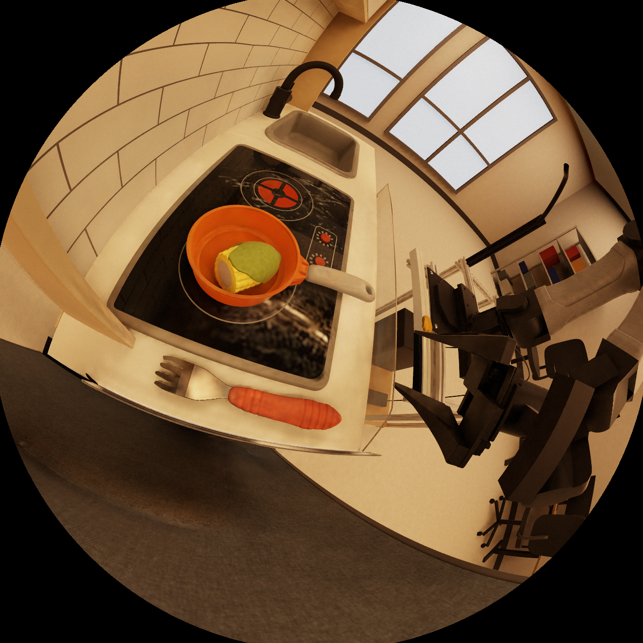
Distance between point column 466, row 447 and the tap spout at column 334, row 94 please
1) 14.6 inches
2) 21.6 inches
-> 2)
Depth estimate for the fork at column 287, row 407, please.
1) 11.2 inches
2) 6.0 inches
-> 2)
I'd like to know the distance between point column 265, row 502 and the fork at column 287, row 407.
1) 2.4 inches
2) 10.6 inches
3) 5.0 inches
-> 2)
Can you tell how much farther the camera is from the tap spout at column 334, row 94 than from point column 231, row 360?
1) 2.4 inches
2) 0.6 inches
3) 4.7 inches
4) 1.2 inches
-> 3)
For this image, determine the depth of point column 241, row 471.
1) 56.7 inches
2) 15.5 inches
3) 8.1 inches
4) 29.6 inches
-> 2)
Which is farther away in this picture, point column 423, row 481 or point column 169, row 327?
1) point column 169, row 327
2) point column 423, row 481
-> 2)
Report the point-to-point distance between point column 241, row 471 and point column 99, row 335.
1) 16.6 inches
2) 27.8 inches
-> 1)
